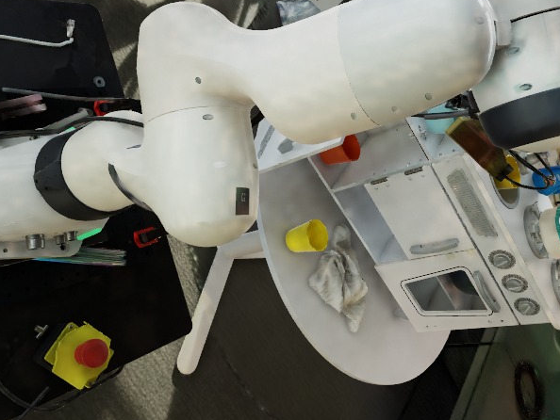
(1) Measure the white cloth @ x=331, y=273 to the stop button @ x=65, y=347, straight line. I need it in inches.
Solution: ~28.9 inches
(2) What's the camera depth reading for the surface at x=544, y=0 (inches)?
Solution: ~17.1 inches
(3) Figure out the depth difference between the surface at x=109, y=61 and the closer stop button @ x=65, y=347
I need it in inches.
Solution: ~8.3 inches
(4) How far off is the white cloth @ x=331, y=273 from whoever took this picture (inches)?
Solution: ~53.9 inches
(5) Could you check which is nearer to the camera, the surface at x=61, y=7 or the surface at x=202, y=193?
Solution: The surface at x=202, y=193
(6) checking depth order, the surface at x=415, y=228 or the surface at x=8, y=287 nearer the camera?
Solution: The surface at x=8, y=287
(7) In this picture, how far from the camera is the surface at x=467, y=82 (inches)?
Solution: ~16.8 inches
